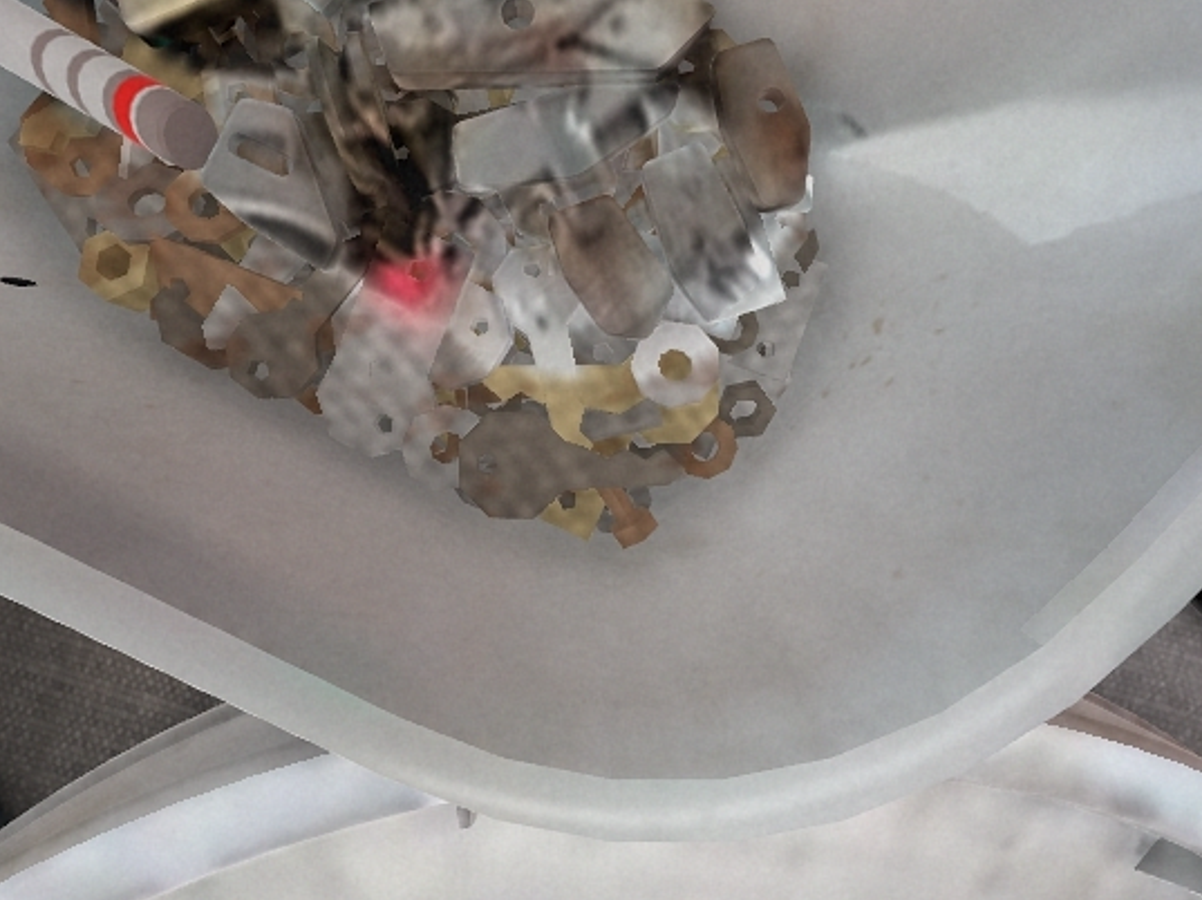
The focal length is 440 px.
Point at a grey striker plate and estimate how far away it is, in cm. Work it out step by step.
Location: (298, 218)
Opposite edges: (257, 231), (311, 145)
Size in the image = √((311 − 257)² + (231 − 145)²) = 102 px
Real size ≈ 1.7 cm
Distance = focal length × real size / size in the image = 440 × 1.7 / 102 = 7.3 cm
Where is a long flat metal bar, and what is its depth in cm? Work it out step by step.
Location: (648, 39)
Opposite edges: (378, 38), (713, 19)
Size in the image = √((713 − 378)² + (38 − 19)²) = 336 px
Real size ≈ 5.6 cm
Distance = focal length × real size / size in the image = 440 × 5.6 / 336 = 7.3 cm
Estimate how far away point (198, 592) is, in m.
0.045
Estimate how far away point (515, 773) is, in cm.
4.5
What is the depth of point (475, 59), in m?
0.073
